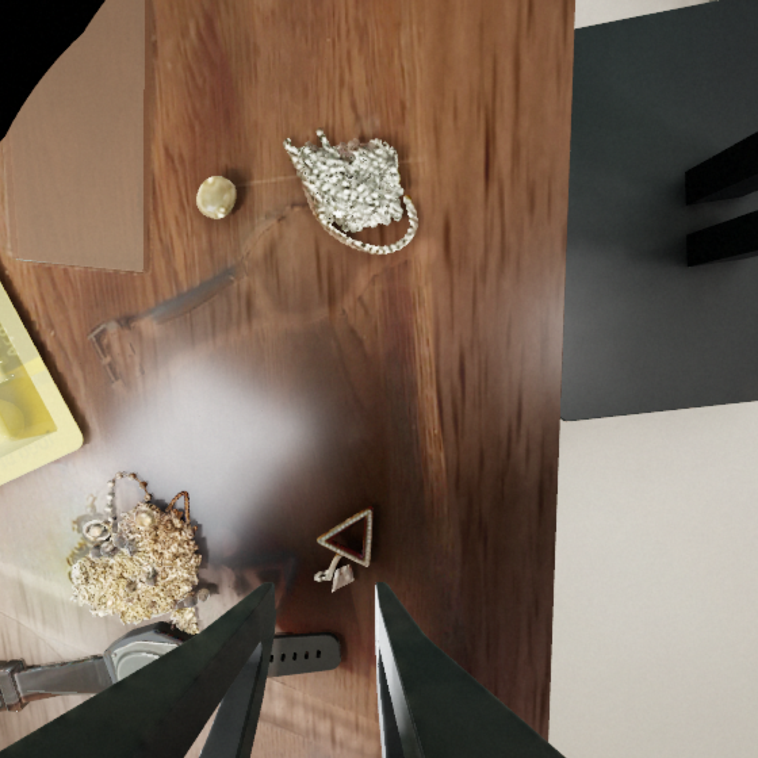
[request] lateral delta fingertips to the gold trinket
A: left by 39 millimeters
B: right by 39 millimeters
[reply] A: left by 39 millimeters
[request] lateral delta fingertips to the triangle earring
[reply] right by 4 millimeters
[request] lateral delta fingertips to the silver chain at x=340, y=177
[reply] right by 3 millimeters
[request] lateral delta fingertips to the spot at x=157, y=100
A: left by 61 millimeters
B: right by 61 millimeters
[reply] A: left by 61 millimeters
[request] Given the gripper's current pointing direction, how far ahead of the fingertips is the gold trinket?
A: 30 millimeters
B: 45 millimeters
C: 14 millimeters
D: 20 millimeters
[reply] B: 45 millimeters
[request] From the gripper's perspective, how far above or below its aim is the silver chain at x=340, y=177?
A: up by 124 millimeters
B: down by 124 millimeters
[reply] A: up by 124 millimeters
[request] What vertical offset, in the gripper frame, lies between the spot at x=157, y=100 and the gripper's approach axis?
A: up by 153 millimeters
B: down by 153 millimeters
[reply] A: up by 153 millimeters
